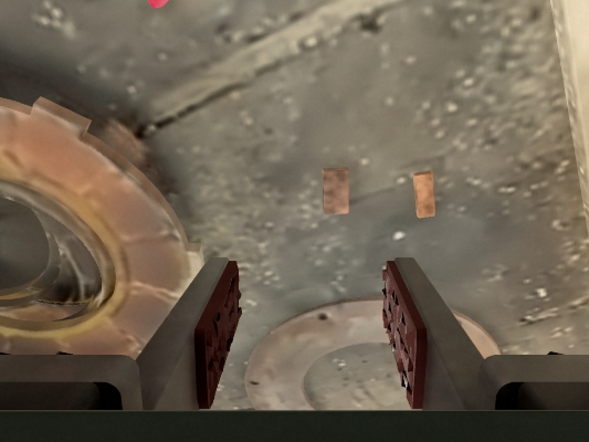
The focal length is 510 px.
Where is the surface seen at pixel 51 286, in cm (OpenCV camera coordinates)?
(-7.7, 2.1, 16.3)

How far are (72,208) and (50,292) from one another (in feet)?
0.157

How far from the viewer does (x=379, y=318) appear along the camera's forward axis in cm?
18.5

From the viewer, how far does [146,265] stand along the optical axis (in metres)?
0.141

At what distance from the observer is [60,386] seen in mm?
57

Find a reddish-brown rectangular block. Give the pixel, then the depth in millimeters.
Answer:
(334, 188), 150 millimeters

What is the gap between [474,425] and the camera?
4.4cm

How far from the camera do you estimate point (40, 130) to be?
0.117 meters

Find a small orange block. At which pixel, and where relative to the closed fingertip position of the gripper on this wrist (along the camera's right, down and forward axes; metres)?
[423,211], offset (0.035, -0.021, 0.023)

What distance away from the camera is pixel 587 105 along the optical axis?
123 mm

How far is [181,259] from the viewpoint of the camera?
140mm

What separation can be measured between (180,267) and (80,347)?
0.167ft

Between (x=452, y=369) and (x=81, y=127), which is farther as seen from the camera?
(x=81, y=127)

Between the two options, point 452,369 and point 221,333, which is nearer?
point 452,369

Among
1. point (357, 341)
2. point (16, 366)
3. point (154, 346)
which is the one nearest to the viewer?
point (16, 366)

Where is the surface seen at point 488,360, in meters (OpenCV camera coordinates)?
(0.024, 0.017, 0.061)

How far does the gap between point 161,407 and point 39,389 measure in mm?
21

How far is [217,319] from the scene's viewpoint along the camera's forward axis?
0.338 ft

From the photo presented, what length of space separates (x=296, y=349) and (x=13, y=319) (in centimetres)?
9.7
